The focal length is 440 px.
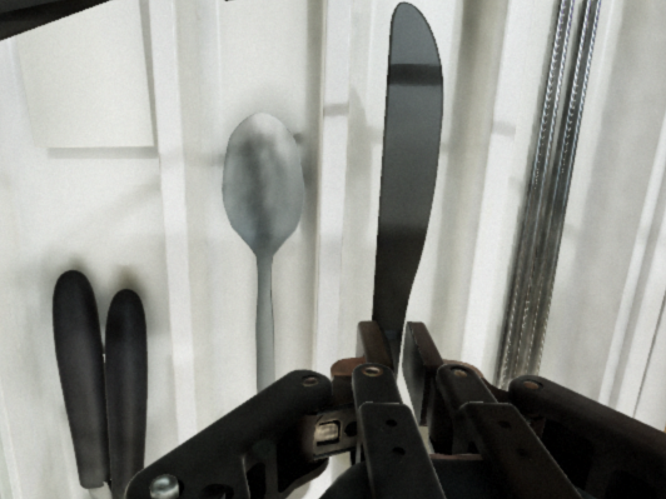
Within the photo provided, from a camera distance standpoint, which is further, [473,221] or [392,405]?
[473,221]

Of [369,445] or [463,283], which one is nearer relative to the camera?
[369,445]

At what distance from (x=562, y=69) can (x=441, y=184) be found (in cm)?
6.9

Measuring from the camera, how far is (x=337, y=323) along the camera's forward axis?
194 millimetres

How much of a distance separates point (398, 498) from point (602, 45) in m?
0.214

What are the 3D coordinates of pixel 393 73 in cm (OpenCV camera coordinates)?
(1.9, -5.6, 14.5)

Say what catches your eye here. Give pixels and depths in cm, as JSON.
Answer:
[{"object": "can opener", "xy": [108, 393], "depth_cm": 21.6}, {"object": "table knife", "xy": [416, 139], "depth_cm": 15.1}, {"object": "utensil", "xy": [555, 183], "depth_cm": 21.3}, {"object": "teaspoon", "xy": [269, 145], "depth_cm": 20.3}]

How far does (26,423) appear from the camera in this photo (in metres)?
0.214

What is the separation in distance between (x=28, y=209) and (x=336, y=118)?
15.6 cm

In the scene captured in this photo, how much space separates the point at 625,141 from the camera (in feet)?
0.656

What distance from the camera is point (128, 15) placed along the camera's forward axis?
0.580 feet

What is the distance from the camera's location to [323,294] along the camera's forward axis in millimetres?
191

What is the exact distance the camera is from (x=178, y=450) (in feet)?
0.287

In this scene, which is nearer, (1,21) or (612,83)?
(1,21)

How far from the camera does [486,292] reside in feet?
0.633

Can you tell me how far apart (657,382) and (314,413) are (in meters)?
0.172

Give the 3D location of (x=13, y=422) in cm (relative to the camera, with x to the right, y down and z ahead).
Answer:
(-15.6, 8.4, 20.5)

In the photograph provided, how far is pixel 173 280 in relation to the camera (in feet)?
0.616
